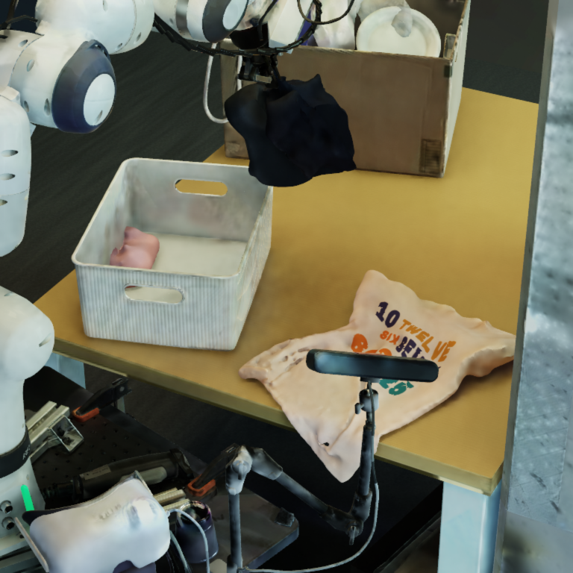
**Question:** What is the distance between the dark cloth at 312,134 and the white rounded equipment at 104,532, measured point to point? (in metres) Return JSON.
**Answer:** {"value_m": 0.84}

**Question:** Estimate the camera's range to the white basket at 192,286. (in metres) Return JSON.
**Answer:** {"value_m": 2.62}

**Question:** Out of pixel 345,564 and pixel 485,334, which one is the farther away? Return JSON.
**Answer:** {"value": "pixel 345,564"}

**Question:** For this image, is the dark cloth at 312,134 less than 5 meters away from the camera? Return JSON.
**Answer:** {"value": true}

**Question:** Where along the depth axis is the white rounded equipment at 104,532, counting from the camera? (in metres) Return JSON.
**Answer:** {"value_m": 2.09}

